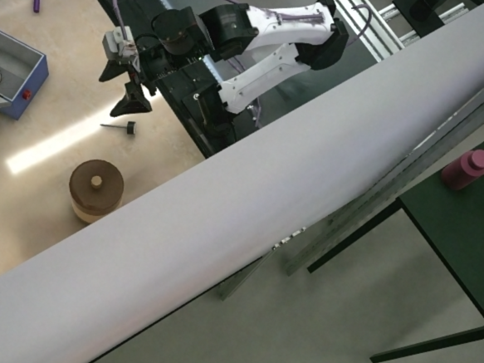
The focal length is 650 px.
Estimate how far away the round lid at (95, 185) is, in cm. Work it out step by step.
Actual size ≈ 11.3 cm
Edge pixels: (68, 185), (123, 185)
Size in pixels = 123 − 68 = 55 px
Distance from the camera = focal length × actual size ÷ size in pixels = 650 × 11.3 ÷ 55 = 133.5 cm
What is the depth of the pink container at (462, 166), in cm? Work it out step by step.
Actual size ≈ 6.4 cm
Edge pixels: (457, 157), (472, 181)
Size in pixels = √((472 − 457)² + (181 − 157)²) = 28 px
Distance from the camera = focal length × actual size ÷ size in pixels = 650 × 6.4 ÷ 28 = 148.6 cm
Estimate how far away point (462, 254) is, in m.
1.536
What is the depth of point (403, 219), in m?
2.365
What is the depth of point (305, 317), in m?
2.230
